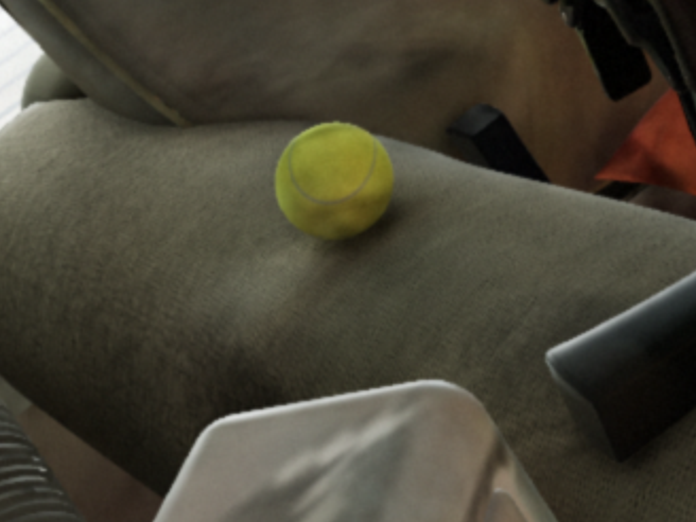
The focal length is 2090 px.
<question>closer to camera: the yellow tennis ball at 321,192 or point 274,461?</question>
<answer>I'd say point 274,461.</answer>
<question>Estimate how far from the lens point 149,431 is. [millimetres]</question>
<answer>Approximately 1231mm.</answer>
<question>i need the depth for point 673,196
[millimetres]</question>
<answer>About 1572mm from the camera.</answer>
<question>Checking: how far is point 298,51 from my camera right now? [millimetres]</question>
<answer>Point 298,51 sits about 1379mm away.</answer>
<question>How far back from the lens is point 310,90? [millimetres]</question>
<answer>1377mm or so.</answer>
<question>Point 495,380 or point 419,397: which one is farther away from the camera?</question>
<answer>Looks like point 495,380.</answer>
<question>what's the real distance point 274,461 to the yellow tennis ball at 321,192
[millimetres]</question>
<answer>Approximately 384mm.</answer>
